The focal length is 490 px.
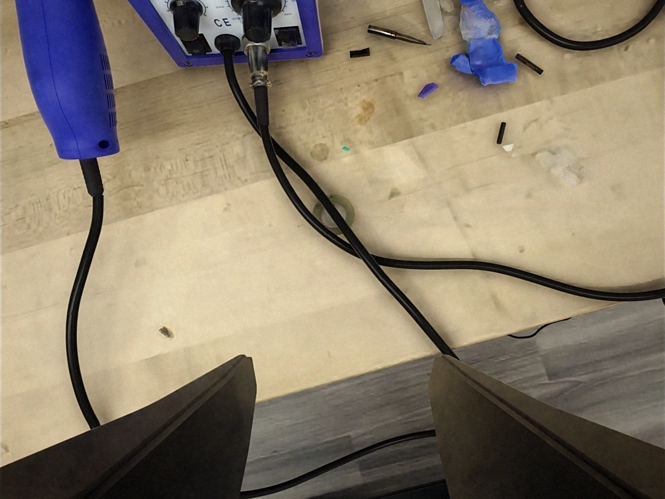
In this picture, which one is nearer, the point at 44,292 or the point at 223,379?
the point at 223,379

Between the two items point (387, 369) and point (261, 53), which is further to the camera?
point (387, 369)

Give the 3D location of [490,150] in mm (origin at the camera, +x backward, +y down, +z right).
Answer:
(-314, -64, 102)

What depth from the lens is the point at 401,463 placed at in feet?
3.829

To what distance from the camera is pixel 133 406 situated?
0.303m

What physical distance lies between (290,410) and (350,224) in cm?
99.0

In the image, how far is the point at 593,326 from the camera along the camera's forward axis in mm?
1188

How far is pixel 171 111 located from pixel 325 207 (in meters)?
0.131

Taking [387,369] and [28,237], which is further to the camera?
[387,369]

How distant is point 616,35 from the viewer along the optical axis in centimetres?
31.6

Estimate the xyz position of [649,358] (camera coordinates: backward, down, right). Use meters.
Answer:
(-1.169, 0.262, 0.763)

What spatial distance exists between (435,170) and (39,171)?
26.6cm

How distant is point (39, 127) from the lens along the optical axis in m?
0.335

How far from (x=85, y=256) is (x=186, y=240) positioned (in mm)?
62

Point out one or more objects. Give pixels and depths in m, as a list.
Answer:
- translucent strip [435, 16]: 0.326 m
- black cable [84, 264]: 0.275 m
- metal cable connector [258, 70]: 0.295 m

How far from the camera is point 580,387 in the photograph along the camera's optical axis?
1.168 meters

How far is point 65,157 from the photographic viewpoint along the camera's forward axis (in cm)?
26.3

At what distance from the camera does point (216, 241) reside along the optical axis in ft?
1.035
